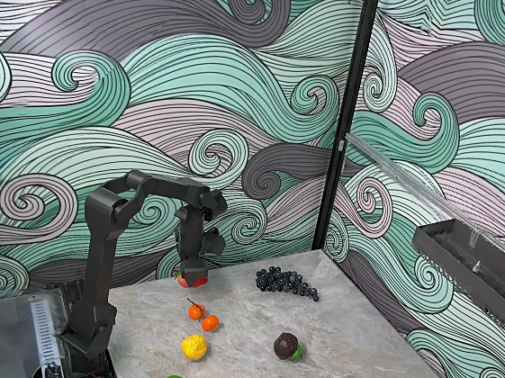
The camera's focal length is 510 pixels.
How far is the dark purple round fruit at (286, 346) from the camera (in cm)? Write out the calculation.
True span: about 6.5 cm
Edges: (273, 348), (300, 345)
Span in the image = sqrt((300 - 273)^2 + (348 - 345)^2) = 27 px
Distance = focal length * true span / span in the image = 510 * 6.5 / 27 = 122.8 cm
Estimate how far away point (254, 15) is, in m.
1.176
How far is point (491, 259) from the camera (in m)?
1.038
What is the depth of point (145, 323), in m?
1.239
